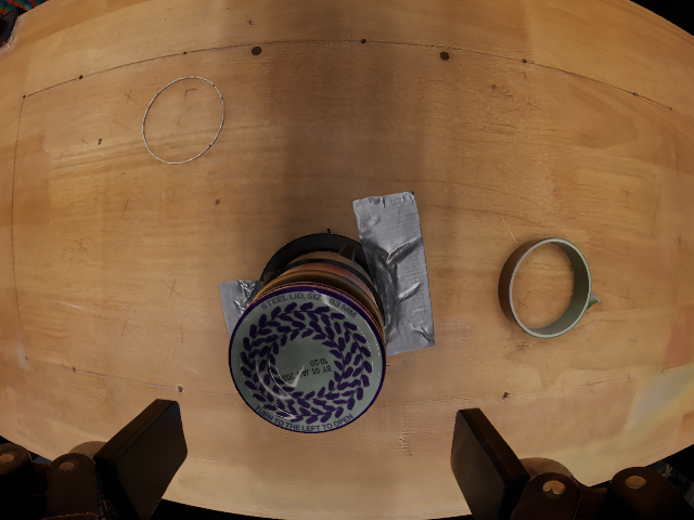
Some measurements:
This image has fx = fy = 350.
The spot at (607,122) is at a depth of 0.259 m.
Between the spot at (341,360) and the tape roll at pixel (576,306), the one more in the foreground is the spot at (341,360).
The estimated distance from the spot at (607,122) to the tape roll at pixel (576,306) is 0.182 m.
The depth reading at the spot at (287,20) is 0.254 m.
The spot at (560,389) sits 0.279 m from the camera.
